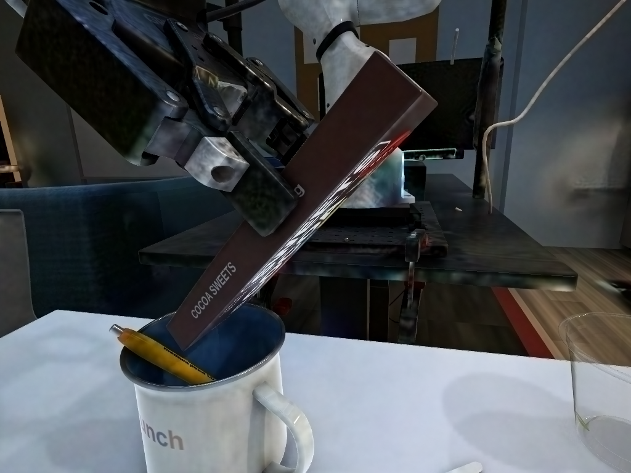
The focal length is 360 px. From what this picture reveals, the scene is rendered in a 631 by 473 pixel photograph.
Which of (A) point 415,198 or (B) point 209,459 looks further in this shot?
(A) point 415,198

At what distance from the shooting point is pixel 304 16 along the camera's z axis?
530 mm

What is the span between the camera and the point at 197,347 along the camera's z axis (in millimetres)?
266

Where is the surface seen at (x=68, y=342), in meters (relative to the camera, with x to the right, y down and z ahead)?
(-0.269, 0.115, 0.388)

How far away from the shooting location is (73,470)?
234 mm

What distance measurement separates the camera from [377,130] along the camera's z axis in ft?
0.388

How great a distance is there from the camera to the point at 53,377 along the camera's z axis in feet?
1.079

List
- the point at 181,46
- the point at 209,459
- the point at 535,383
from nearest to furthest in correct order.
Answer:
1. the point at 181,46
2. the point at 209,459
3. the point at 535,383

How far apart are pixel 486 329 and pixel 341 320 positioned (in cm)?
145.6

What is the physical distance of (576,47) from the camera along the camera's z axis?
57.8 cm

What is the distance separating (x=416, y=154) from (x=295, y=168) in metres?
0.886

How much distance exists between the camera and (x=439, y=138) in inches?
37.57

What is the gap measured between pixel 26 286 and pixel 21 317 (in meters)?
0.081

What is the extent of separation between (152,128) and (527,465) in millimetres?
285

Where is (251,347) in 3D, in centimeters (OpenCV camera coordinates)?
(-4.8, 8.3, 26.8)

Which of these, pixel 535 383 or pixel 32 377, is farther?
pixel 32 377

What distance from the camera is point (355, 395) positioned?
0.967 feet
